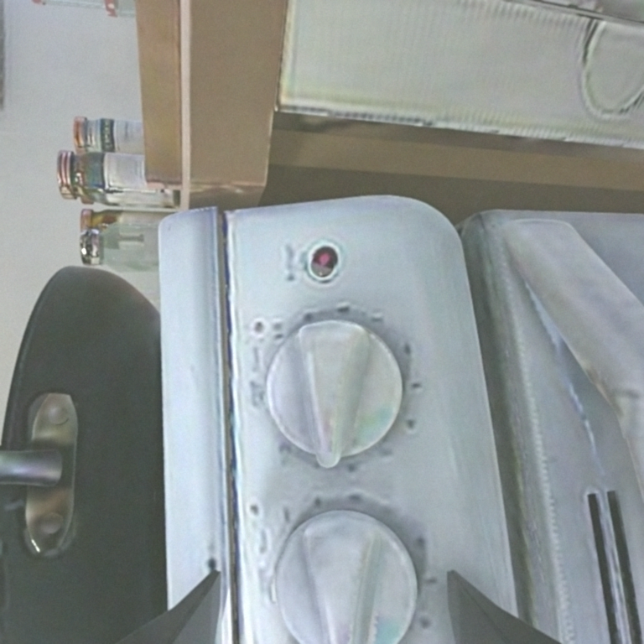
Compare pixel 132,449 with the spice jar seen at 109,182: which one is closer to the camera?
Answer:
Pixel 132,449.
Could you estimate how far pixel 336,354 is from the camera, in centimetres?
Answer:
Approx. 16.1 centimetres.
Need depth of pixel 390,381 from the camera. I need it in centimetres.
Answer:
Approx. 17.5 centimetres.
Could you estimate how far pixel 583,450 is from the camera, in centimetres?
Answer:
Approx. 19.7 centimetres.
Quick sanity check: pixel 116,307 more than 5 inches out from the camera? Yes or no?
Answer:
Yes.
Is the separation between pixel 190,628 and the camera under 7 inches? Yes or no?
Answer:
Yes.
